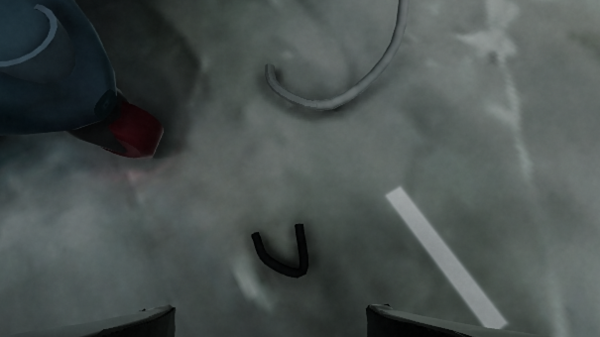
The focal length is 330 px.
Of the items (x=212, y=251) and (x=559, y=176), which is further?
(x=559, y=176)

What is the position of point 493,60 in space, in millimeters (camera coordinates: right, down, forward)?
(134, -79, 249)

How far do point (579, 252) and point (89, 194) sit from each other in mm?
267

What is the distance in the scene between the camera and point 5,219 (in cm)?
16.7

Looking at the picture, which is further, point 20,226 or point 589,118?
point 589,118

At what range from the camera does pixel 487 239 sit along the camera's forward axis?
0.655ft

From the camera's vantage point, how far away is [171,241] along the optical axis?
6.93 inches

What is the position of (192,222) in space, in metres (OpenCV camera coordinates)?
(-0.061, 0.028, 0.181)

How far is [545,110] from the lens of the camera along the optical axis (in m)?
0.24

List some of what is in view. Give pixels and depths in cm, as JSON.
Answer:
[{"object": "black curved tube", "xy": [301, 240], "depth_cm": 18.0}, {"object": "grey curved cord", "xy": [367, 80], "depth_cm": 20.1}]

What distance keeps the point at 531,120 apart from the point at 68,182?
0.943ft

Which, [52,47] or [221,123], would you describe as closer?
[52,47]

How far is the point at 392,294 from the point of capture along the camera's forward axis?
18.2 centimetres

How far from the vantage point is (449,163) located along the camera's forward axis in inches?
8.43

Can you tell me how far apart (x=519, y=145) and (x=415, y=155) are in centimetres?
6.6

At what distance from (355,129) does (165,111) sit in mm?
122

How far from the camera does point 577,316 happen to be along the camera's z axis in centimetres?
19.1

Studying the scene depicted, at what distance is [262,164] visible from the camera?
7.81 inches
